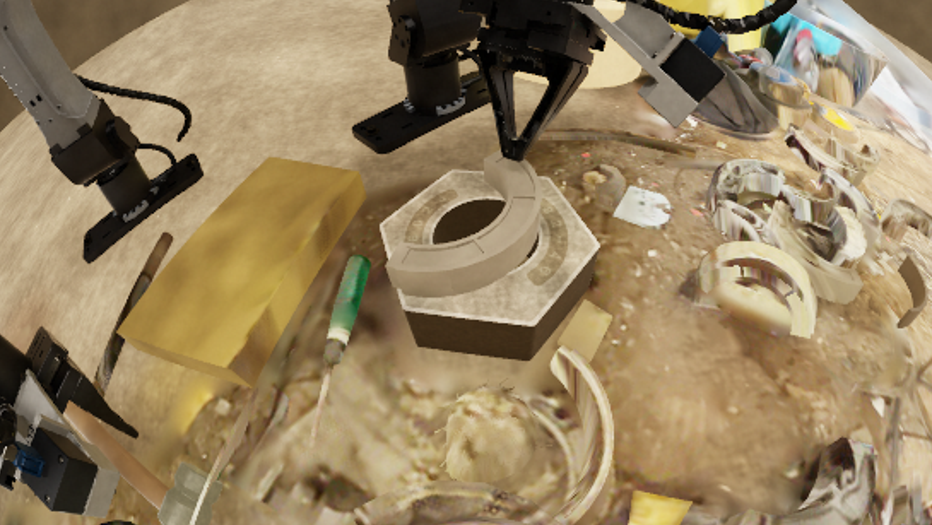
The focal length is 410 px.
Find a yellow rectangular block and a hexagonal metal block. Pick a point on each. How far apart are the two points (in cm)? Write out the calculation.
Yellow rectangular block: pixel (195, 306), depth ~ 25.0 cm
Hexagonal metal block: pixel (448, 325), depth ~ 23.5 cm
Offset across the image ~ 20.0 cm
Depth offset = 25.0 - 23.5 = 1.5 cm
Distance = sqrt(offset across the image**2 + depth offset**2) = sqrt(20.0**2 + 1.5**2) = 20.1 cm
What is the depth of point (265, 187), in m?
0.332
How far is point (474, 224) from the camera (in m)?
0.304
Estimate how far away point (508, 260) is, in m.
0.234
